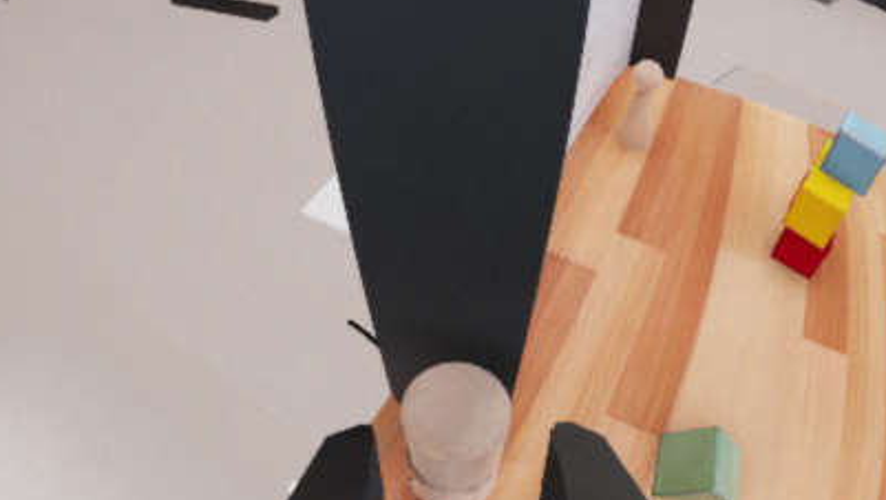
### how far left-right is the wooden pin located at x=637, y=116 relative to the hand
Right: 11.7 centimetres.

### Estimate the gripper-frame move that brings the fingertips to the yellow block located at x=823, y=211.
Right: 18.8 centimetres, then up: 1.0 centimetres, then forward: 12.5 centimetres.

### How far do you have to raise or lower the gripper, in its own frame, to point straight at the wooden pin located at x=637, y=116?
Up: 3.2 centimetres.

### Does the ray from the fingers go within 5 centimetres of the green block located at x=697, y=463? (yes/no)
No.

